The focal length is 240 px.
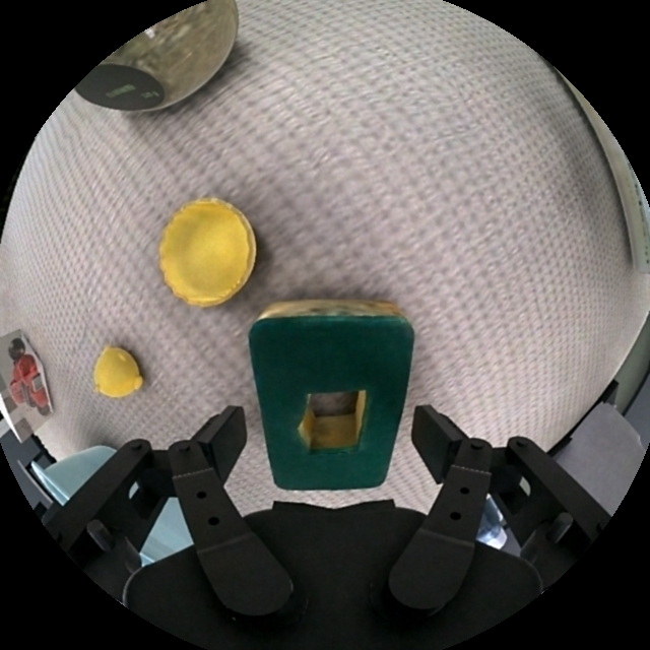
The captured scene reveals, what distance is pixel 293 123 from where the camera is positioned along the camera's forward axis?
9.0 centimetres

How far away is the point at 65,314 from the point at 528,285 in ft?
1.192

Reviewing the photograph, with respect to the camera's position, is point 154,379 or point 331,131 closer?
point 331,131

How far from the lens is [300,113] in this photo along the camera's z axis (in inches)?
3.45

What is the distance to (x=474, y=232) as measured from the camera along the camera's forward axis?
106 mm

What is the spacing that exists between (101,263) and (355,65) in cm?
20.4

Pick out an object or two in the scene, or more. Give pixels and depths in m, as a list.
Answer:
- small yellow cup (196, 248): 0.105 m
- yellow toy duck (117, 383): 0.105 m

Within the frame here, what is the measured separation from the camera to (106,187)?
9.3 centimetres

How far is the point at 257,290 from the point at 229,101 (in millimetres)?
114

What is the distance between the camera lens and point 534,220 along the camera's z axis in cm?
10.1

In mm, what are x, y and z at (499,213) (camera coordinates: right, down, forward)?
(101, -65, 102)

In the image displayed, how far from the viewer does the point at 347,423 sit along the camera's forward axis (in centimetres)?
13.1

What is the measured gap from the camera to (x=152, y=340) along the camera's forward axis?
0.126m

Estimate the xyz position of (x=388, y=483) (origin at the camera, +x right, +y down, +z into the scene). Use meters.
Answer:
(0.054, 0.135, 0.166)

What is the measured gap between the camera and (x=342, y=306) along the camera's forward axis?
103 millimetres

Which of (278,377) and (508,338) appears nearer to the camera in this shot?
(278,377)

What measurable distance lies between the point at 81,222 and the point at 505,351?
1.049ft
